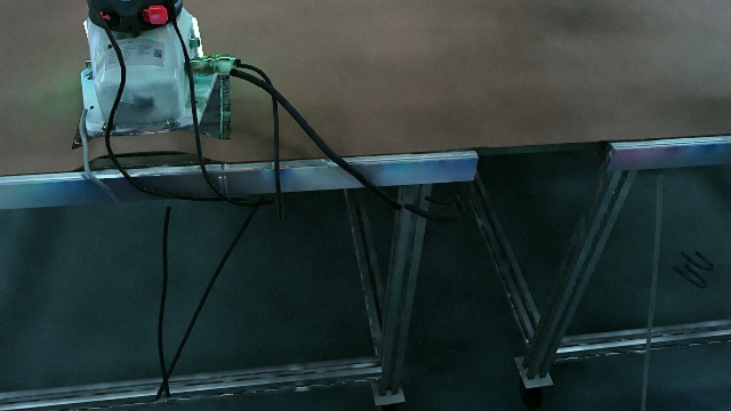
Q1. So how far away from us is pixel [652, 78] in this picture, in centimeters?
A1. Roughly 102.0 cm

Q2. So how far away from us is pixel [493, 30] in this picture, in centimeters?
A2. Roughly 110.9 cm

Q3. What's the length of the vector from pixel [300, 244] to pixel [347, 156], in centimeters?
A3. Roughly 92.0 cm

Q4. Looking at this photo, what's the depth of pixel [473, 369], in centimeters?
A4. Roughly 147.8 cm

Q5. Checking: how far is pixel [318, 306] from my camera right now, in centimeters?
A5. Roughly 158.6 cm

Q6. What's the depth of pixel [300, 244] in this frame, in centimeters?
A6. Roughly 173.4 cm

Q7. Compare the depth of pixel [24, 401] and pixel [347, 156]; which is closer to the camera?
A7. Pixel [347, 156]

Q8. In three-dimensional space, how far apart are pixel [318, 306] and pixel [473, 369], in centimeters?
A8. Roughly 40.1 cm

